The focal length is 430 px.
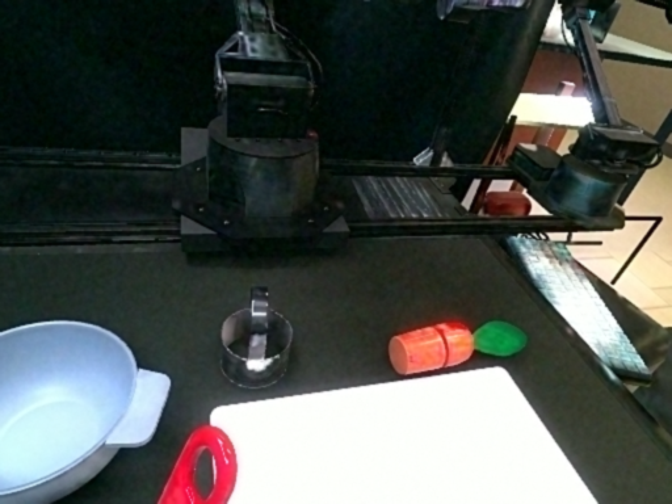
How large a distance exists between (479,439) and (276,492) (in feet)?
0.545

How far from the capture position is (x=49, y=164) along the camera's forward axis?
564 millimetres

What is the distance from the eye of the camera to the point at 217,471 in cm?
13.0

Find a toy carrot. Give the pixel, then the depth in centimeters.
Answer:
[460, 339], 39.1 centimeters

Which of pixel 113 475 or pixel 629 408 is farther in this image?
pixel 629 408

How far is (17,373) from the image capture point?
1.019 feet

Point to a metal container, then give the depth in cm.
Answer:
[244, 374], 34.6 cm

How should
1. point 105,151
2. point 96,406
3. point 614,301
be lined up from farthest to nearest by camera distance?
point 614,301 → point 105,151 → point 96,406

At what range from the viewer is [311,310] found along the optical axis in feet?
1.448

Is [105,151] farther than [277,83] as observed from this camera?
Yes

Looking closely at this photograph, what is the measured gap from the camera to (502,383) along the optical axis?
1.301 feet

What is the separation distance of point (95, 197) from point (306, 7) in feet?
1.218

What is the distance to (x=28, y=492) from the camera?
0.750 feet

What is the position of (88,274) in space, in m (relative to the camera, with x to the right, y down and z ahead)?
(-0.244, 0.023, 0.427)

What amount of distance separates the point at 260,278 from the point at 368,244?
0.154 metres

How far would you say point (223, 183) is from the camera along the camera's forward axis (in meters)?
0.468

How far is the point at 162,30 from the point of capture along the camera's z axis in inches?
21.79

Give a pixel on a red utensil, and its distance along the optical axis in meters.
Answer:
(218, 439), 0.133 meters

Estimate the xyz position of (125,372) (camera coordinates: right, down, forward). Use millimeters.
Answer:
(-153, 87, 313)

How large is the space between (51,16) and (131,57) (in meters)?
0.091
